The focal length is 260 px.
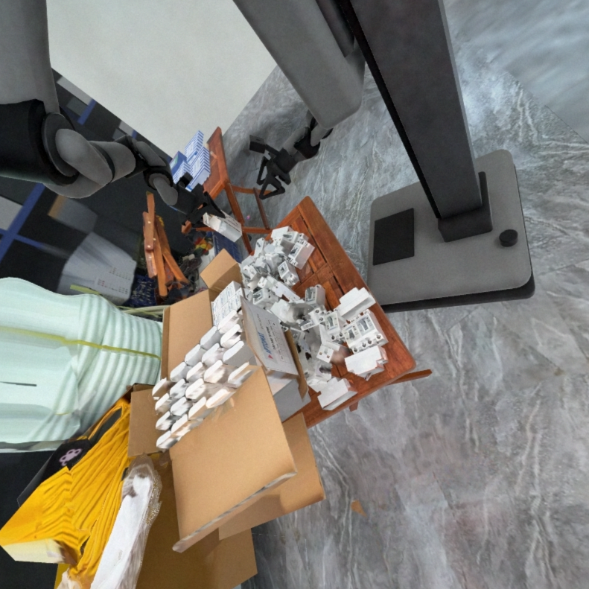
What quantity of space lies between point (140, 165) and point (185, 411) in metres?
0.503

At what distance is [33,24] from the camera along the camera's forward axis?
275 mm

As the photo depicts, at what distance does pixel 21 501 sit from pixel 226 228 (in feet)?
2.383

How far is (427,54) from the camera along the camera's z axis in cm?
43.6

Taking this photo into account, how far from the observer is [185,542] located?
1.229ft

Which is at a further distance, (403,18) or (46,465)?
(46,465)

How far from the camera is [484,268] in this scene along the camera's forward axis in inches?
28.15

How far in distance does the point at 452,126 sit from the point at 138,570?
0.905 meters

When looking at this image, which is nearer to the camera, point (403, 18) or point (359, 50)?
point (403, 18)

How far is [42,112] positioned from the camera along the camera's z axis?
0.292m

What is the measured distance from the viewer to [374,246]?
3.250 ft

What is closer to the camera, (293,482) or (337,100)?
(293,482)

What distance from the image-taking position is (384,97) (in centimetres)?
51.1

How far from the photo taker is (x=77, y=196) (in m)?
0.390

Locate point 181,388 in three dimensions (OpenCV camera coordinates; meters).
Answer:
(-0.217, 0.185, 0.496)

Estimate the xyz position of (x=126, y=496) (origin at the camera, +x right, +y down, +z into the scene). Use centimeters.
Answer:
(-27.5, 33.6, 41.3)

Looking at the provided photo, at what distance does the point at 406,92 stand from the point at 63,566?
113.6 cm
